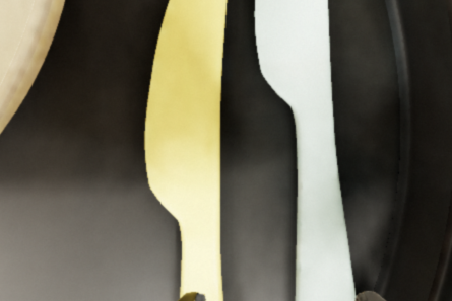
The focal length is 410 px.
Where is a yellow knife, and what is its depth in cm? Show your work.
Position in the image: (176, 104)
Opposite edges: (147, 173), (220, 173)
Size in pixels = 220 - 147 = 73 px
Real size ≈ 2.2 cm
Distance = focal length * real size / size in pixels = 410 * 2.2 / 73 = 12.4 cm
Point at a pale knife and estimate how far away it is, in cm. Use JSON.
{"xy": [278, 38], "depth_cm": 12.1}
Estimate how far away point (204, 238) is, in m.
0.126
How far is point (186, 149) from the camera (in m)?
0.122
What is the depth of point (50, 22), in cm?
7.9
